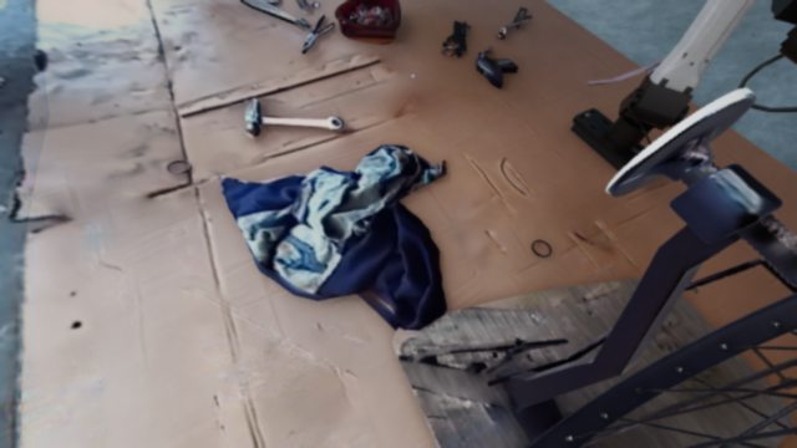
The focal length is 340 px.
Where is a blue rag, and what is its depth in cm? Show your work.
Position in the image: (385, 258)
Edges: (244, 237), (430, 237)
Span in pixels = 430 - 244 = 186 px
Actual span ≈ 28.6 cm
Distance = focal length * actual span / span in pixels = 340 * 28.6 / 186 = 52.3 cm
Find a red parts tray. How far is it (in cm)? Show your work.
Position in the image: (367, 30)
Edges: (338, 22), (400, 22)
Span in pixels = 400 - 338 = 62 px
Actual span ≈ 15.5 cm
Distance = focal length * actual span / span in pixels = 340 * 15.5 / 62 = 85.0 cm
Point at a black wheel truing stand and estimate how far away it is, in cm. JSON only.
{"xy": [532, 395], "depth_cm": 37.9}
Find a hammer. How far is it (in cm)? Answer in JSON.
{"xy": [253, 113], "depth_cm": 66.0}
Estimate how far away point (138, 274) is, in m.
0.50
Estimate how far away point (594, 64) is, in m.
0.90
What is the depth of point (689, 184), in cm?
16.7
